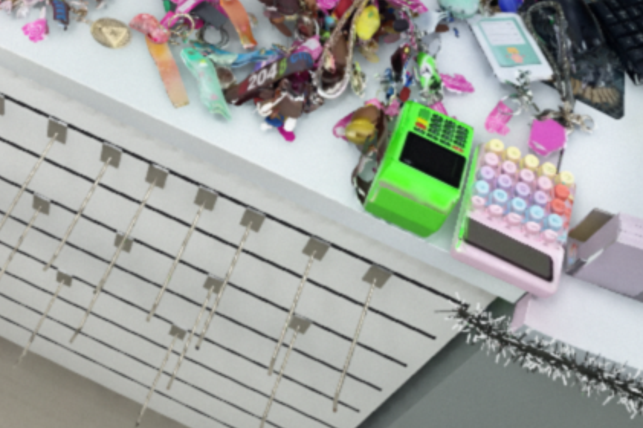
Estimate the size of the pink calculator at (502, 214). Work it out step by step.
True size ≈ 11.6 cm
Opposite edges: (461, 204), (567, 230)
Size in pixels = sqrt((567 - 461)^2 + (230 - 204)^2) = 109 px
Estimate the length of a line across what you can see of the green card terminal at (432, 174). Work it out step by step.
True size ≈ 8.6 cm
Opposite edges: (383, 155), (462, 186)
Size in pixels = sqrt((462 - 383)^2 + (186 - 155)^2) = 85 px
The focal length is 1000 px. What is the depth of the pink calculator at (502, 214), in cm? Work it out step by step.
Distance = focal length * true size / size in pixels = 1000 * 11.6 / 109 = 106.4 cm
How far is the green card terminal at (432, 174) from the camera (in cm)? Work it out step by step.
Distance = focal length * true size / size in pixels = 1000 * 8.6 / 85 = 101.2 cm
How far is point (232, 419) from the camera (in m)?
1.77
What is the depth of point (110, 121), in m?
1.18
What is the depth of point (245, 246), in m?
1.28
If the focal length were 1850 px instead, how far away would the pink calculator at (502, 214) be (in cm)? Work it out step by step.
Distance = focal length * true size / size in pixels = 1850 * 11.6 / 109 = 196.9 cm
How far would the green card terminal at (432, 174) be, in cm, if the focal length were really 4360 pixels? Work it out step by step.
Distance = focal length * true size / size in pixels = 4360 * 8.6 / 85 = 441.1 cm
